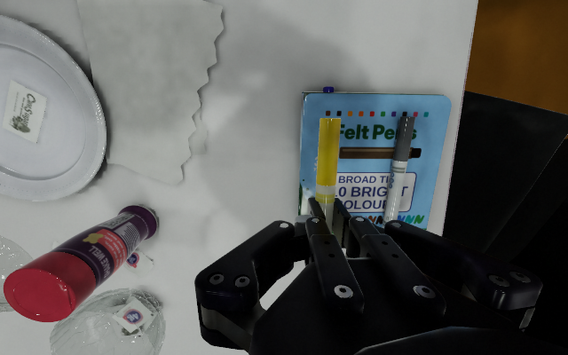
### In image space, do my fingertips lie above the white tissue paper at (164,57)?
No

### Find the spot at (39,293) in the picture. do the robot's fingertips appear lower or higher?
Higher

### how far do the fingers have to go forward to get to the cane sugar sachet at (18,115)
~3.5 in

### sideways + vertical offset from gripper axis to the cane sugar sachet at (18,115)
Left by 12.5 in / up by 2.8 in

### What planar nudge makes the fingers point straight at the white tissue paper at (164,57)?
Left by 6.0 in / up by 5.1 in

